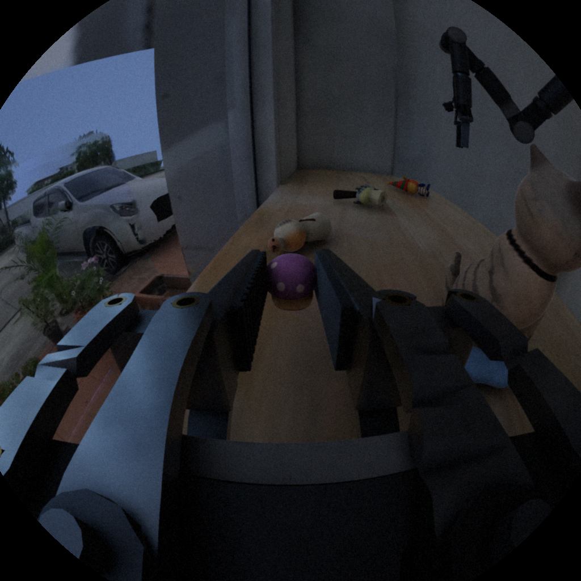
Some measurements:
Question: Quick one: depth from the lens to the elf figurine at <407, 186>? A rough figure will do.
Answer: 17 inches

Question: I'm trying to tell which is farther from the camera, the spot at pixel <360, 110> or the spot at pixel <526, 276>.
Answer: The spot at pixel <360, 110>

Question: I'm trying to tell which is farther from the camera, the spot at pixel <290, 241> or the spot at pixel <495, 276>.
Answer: The spot at pixel <290, 241>

